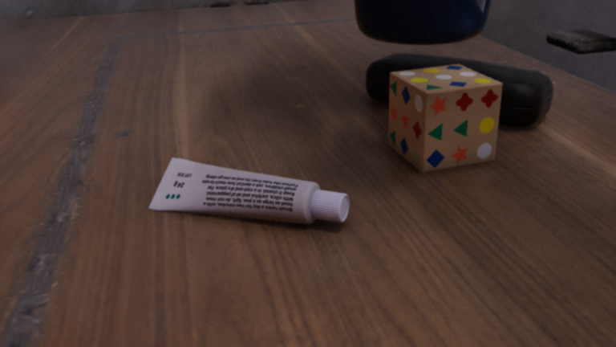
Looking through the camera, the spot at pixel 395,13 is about 294 mm away.
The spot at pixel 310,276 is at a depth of 290 mm.
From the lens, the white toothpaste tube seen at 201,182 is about 356 mm away.
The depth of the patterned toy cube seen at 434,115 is 379 mm.
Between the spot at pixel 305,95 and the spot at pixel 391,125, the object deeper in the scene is the spot at pixel 305,95.
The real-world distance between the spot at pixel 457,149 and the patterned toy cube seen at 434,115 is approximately 33 mm.
